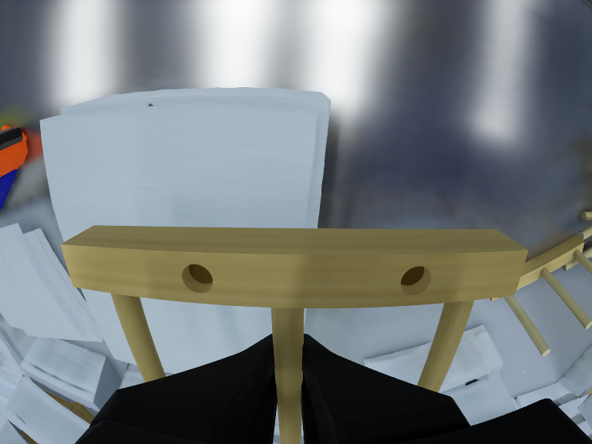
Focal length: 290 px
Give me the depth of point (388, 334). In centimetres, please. 27.2 centimetres
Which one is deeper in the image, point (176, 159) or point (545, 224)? point (545, 224)
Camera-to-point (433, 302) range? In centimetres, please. 6.7 centimetres
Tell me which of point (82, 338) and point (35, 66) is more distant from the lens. point (82, 338)
